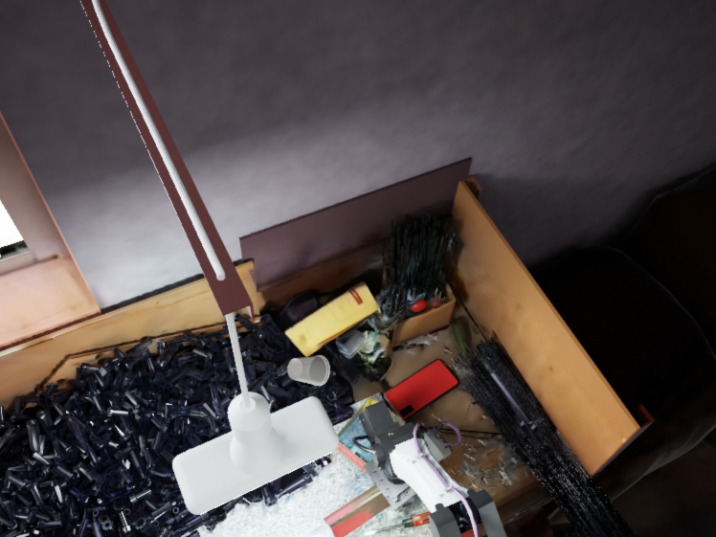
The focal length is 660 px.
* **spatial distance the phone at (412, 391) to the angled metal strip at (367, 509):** 0.29m
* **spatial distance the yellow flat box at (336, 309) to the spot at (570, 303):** 0.78m
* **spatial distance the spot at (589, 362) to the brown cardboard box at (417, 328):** 0.44m
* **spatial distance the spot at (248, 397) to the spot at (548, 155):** 1.19m
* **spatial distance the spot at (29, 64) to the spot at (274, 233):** 0.57m
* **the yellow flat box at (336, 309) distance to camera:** 1.46m
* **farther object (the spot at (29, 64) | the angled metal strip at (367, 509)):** the angled metal strip at (367, 509)
